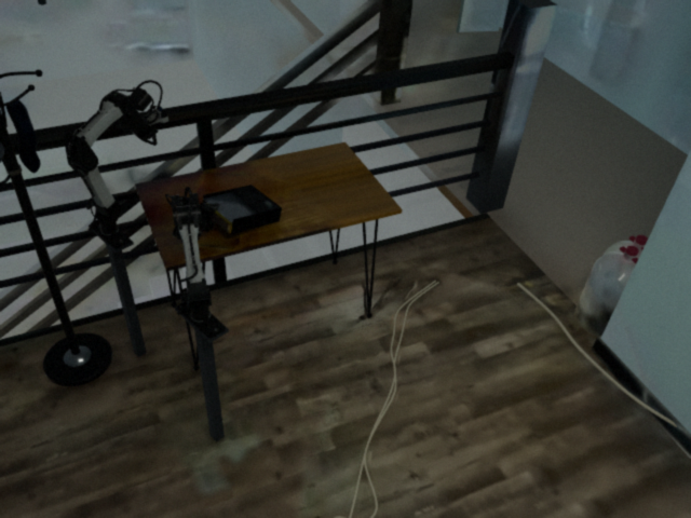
The estimated distance from the black coat stand at (84,363) to the black box at (245,203) is 1.11 meters.
The estimated distance from the spot at (283,515) to the spot at (229,480) is 0.27 meters.
The estimated distance from the spot at (438,232) to the spot at (119,132) is 1.94 meters.
The estimated distance from the spot at (310,403) to the spot at (379,199) is 0.97 meters.
From the viewpoint of this photo, the black box at (245,203) is 2.65 meters away.
Between the spot at (119,132) and the spot at (424,309), the one closer to the camera is the spot at (119,132).
Along the camera's viewing axis, the black coat stand at (84,363) is 2.98 meters out.
